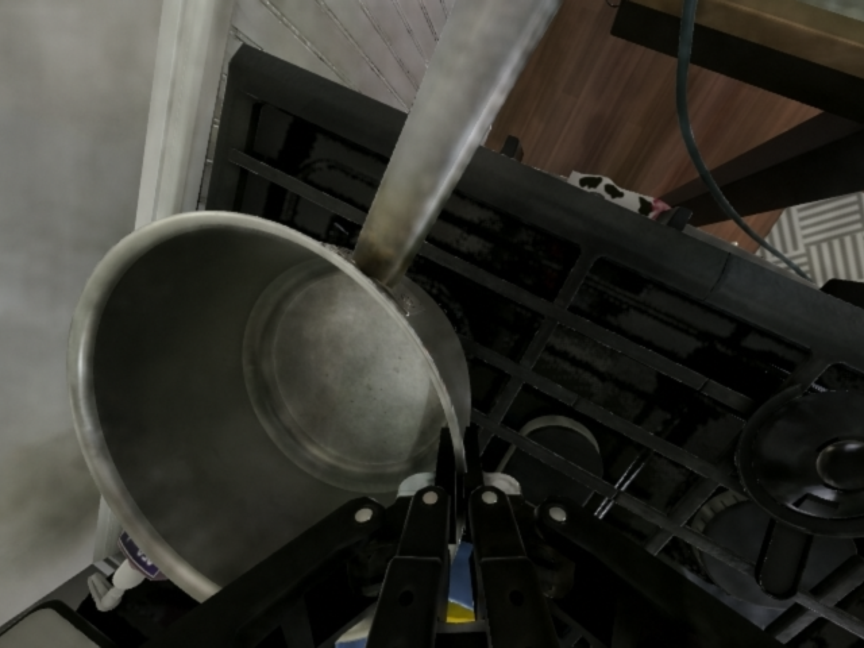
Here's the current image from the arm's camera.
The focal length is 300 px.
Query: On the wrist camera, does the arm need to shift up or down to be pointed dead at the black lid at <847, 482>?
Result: down
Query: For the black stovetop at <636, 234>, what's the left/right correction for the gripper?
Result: right 11.1 centimeters
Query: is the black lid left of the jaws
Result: no
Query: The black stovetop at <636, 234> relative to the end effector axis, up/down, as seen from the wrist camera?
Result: up 9.8 centimeters
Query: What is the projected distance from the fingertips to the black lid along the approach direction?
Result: ~3.5 centimeters
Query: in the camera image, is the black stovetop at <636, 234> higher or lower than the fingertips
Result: higher
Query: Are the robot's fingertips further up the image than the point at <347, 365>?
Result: no
